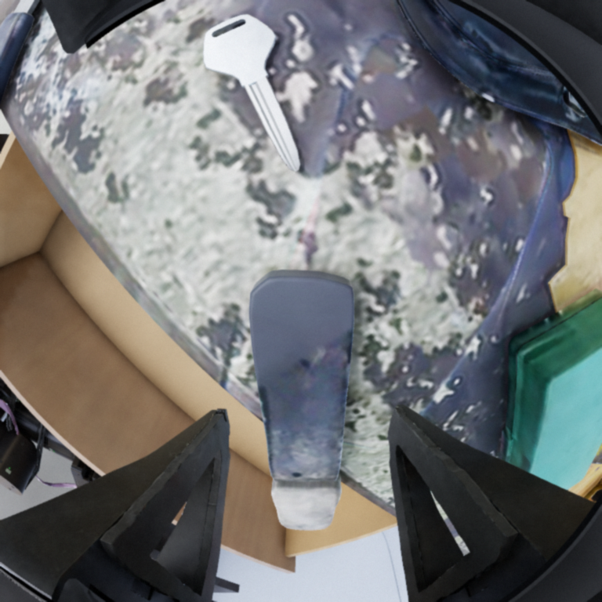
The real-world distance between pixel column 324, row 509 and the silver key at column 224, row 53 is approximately 0.21 meters.
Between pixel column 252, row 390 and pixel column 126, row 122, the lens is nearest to pixel column 126, row 122.
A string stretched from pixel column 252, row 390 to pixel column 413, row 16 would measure 0.15 meters.
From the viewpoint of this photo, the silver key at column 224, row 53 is 0.07 meters away.
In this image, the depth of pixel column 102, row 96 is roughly 0.08 meters.
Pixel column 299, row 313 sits 0.10 meters from the camera.
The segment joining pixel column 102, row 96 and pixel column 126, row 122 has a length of 0.02 meters.
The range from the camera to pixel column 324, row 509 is 0.14 meters.
